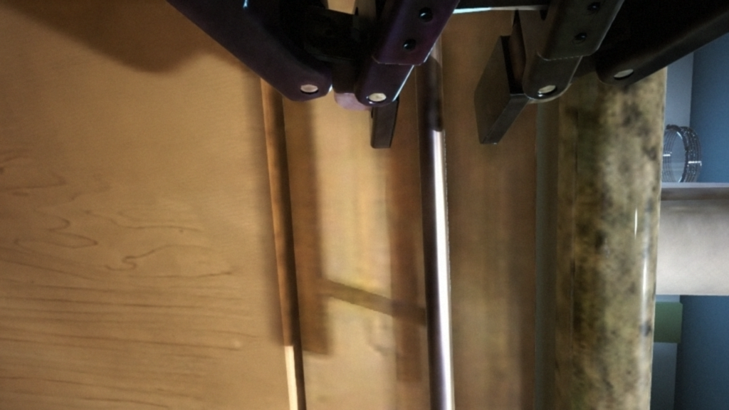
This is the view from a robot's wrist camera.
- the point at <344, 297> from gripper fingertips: 10.2 centimetres
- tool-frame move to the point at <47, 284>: 21.0 centimetres left, 5.1 centimetres down, 11.0 centimetres forward
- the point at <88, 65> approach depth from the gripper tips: 5.0 centimetres
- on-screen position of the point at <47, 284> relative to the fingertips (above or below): below
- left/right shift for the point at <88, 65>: 16.9 centimetres left
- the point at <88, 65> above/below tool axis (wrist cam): 5.6 centimetres up
